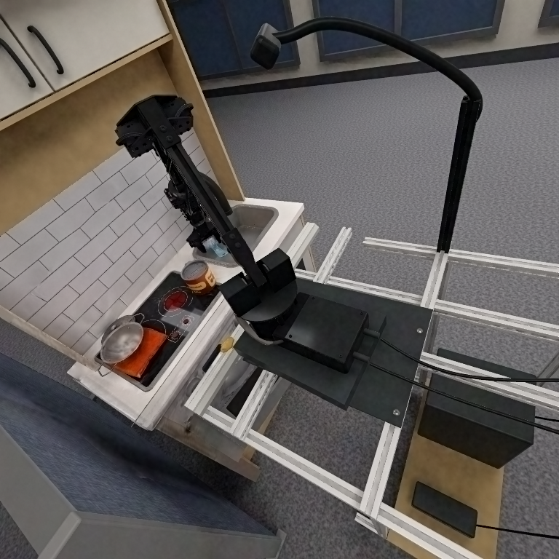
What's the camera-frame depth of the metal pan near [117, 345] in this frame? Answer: The metal pan near [117, 345] sits about 26.1 in away.
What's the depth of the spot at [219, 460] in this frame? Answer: The spot at [219, 460] sits about 30.8 in away.
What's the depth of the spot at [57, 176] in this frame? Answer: The spot at [57, 176] sits about 22.9 in away.
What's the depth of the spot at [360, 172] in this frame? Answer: The spot at [360, 172] sits about 80.2 in away.
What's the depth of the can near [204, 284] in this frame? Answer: The can near [204, 284] sits about 27.5 in away.
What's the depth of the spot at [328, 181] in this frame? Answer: The spot at [328, 181] sits about 81.2 in away.
